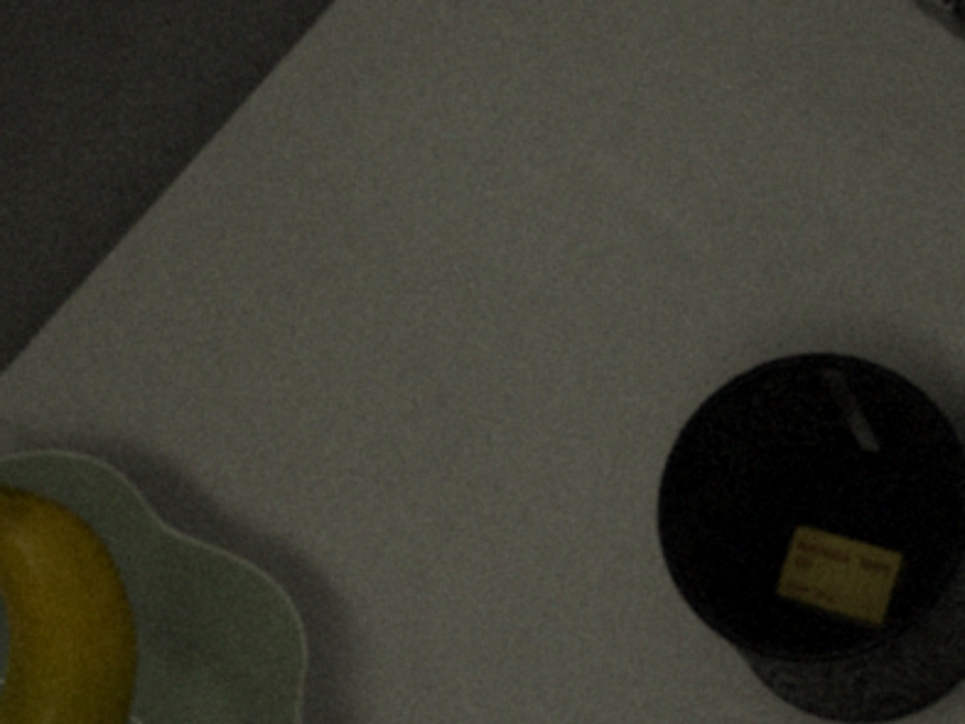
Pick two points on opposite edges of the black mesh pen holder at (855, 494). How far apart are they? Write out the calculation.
Actual span: about 8.0 cm
Edge pixels: (731, 642), (949, 424)
Apparent span = sqrt((949 - 731)^2 + (642 - 424)^2) = 308 px
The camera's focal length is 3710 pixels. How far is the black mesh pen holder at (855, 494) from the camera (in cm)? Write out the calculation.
Depth = focal length * actual span / apparent span = 3710 * 8.0 / 308 = 96.4 cm
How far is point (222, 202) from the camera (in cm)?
111.6
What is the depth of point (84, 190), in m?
1.09
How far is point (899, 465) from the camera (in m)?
1.07
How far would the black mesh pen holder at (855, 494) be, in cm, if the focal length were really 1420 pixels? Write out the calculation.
Depth = focal length * actual span / apparent span = 1420 * 8.0 / 308 = 36.9 cm
